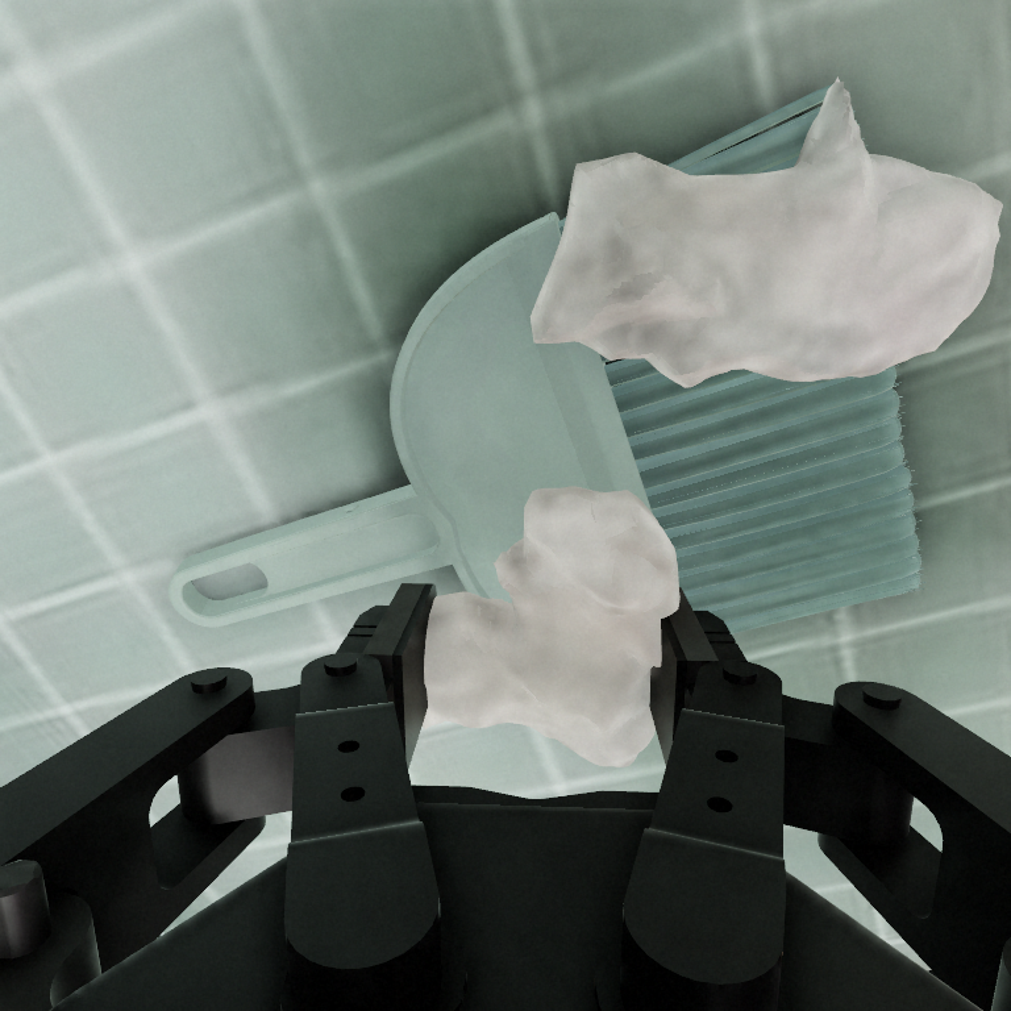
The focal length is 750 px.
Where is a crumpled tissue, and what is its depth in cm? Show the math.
Location: (568, 657)
Endpoints: (531, 727), (577, 487)
Size in the image = √((577 − 531)² + (727 − 487)²) = 244 px
True size ≈ 5.0 cm
Depth = focal length × true size / size in the image = 750 × 5.0 / 244 = 15.4 cm
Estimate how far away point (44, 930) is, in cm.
7.4
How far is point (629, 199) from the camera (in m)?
0.14
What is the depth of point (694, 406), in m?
0.17
